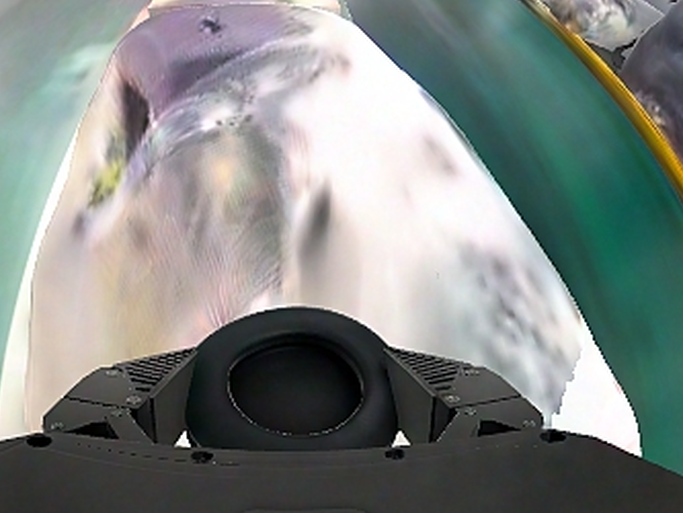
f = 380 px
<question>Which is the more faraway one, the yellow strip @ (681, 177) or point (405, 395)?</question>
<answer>the yellow strip @ (681, 177)</answer>
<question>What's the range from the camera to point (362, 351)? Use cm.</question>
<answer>roughly 16.3 cm</answer>
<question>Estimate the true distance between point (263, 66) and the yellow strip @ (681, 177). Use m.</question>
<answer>roughly 0.566 m</answer>
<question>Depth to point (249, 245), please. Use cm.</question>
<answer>roughly 49.9 cm</answer>
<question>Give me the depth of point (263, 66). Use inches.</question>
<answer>roughly 16.5 in</answer>
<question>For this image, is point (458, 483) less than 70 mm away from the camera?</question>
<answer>yep</answer>
